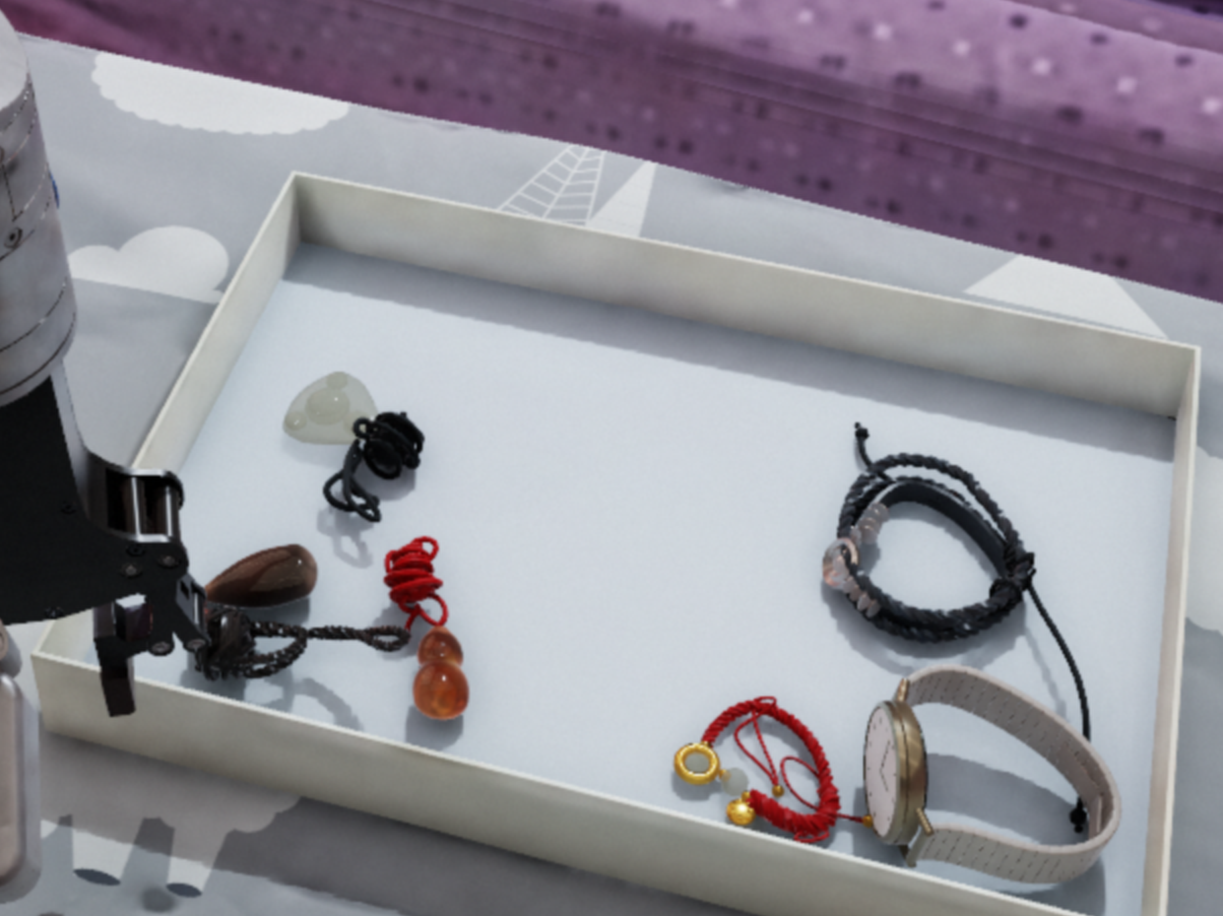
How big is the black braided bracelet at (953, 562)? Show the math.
Real span: about 6.3 cm
Opposite edges: (841, 513), (1023, 593)
Apparent span = sqrt((1023 - 841)^2 + (593 - 513)^2) = 199 px
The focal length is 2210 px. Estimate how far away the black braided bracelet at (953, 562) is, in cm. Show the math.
Distance = focal length * real span / apparent span = 2210 * 6.3 / 199 = 70.0 cm
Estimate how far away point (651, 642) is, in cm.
70.8
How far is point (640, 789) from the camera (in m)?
0.667
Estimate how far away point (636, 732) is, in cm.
68.2
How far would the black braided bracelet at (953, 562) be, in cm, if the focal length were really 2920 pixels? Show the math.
Distance = focal length * real span / apparent span = 2920 * 6.3 / 199 = 92.4 cm
